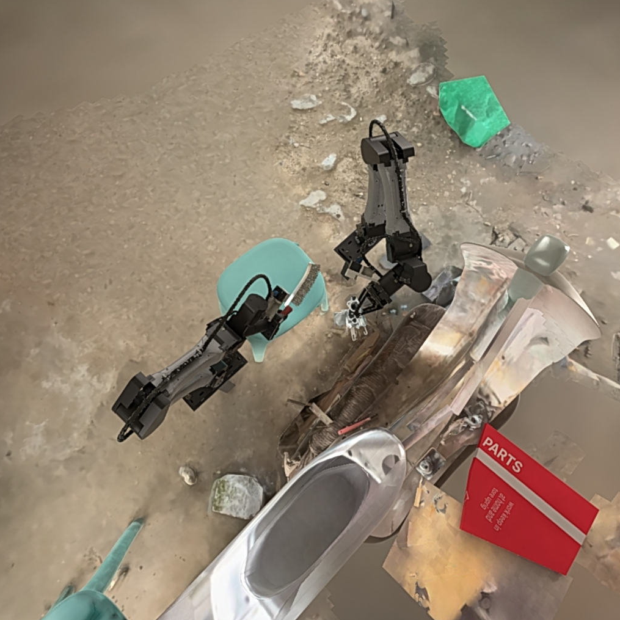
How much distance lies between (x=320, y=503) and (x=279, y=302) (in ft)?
1.62

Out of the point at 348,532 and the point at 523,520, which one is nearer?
the point at 348,532

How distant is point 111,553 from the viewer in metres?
1.32

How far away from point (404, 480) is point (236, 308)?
2.307 feet

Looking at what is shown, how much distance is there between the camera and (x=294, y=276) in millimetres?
1320

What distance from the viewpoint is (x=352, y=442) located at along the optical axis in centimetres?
84.5

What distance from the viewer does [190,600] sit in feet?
2.45

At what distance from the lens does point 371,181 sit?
3.664 feet

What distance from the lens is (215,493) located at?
4.899 ft

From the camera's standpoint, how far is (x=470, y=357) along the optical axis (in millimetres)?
1126

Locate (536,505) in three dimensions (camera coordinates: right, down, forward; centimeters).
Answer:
(61.1, 52.9, 111.3)

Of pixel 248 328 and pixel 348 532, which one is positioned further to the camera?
pixel 248 328

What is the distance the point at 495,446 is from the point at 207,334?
0.83 metres

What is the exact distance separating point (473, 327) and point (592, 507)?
0.58 metres

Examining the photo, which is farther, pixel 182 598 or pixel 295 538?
pixel 295 538

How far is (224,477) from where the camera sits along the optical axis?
1508mm

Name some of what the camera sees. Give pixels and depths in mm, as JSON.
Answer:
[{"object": "bright green chunk", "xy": [476, 98], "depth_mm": 1882}, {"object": "teal seat", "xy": [69, 608], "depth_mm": 1075}, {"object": "red box", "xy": [548, 533], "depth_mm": 1100}, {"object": "silver carburetor", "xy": [339, 319], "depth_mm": 1116}, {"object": "brush", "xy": [292, 298], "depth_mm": 1220}]

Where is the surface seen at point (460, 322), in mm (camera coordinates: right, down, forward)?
(428, 35, 1172)
